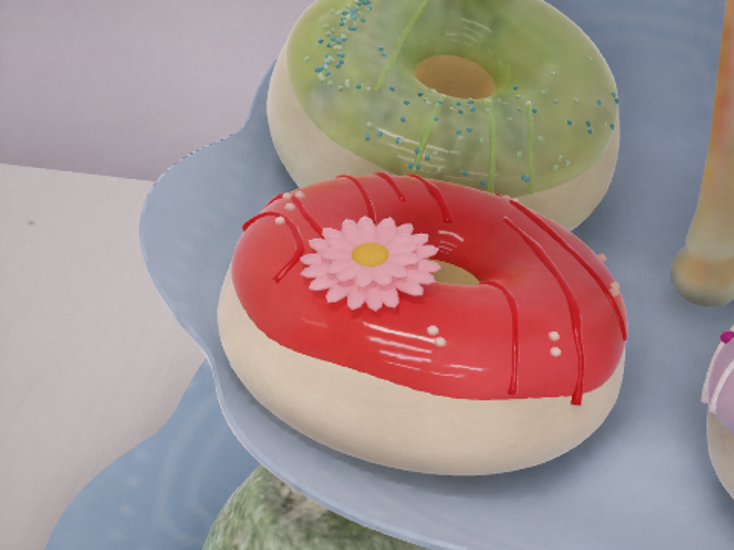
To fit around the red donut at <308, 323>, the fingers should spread 6 cm.
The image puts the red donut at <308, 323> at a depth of 27 cm.
